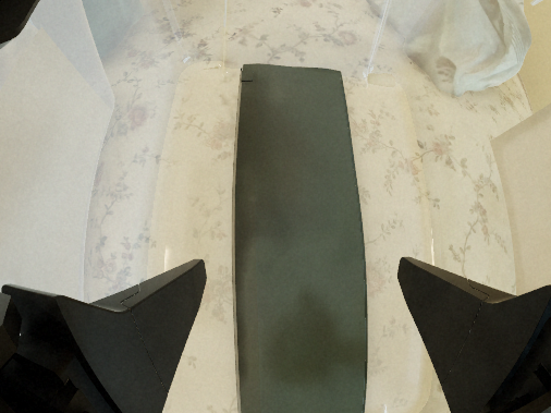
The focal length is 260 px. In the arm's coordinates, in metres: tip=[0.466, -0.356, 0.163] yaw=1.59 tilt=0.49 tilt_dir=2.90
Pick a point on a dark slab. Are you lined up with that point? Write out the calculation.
Dark slab: at (325, 339)
Spot straight below the gripper: (277, 266)
Error right in the image ≈ 0.044 m
Error up in the image ≈ -0.069 m
Image right, in the arm's axes = (cos(yaw), sin(yaw)) = (cos(1.59), sin(1.59)) = (-0.019, 1.000)
Image up, in the arm's axes = (-sin(yaw), cos(yaw)) = (-1.000, -0.019)
Move = error right × image right + error up × image up = 0.044 × (-0.019, 1.000) + (-0.069) × (-1.000, -0.019) = (0.068, 0.045) m
Goal = tip + move = (0.466, -0.356) + (0.068, 0.045) = (0.534, -0.311) m
Length of the move = √(0.068² + 0.045²) = 0.082 m
Lined up (within 0.02 m)? 0.082 ≥ 0.02, so no
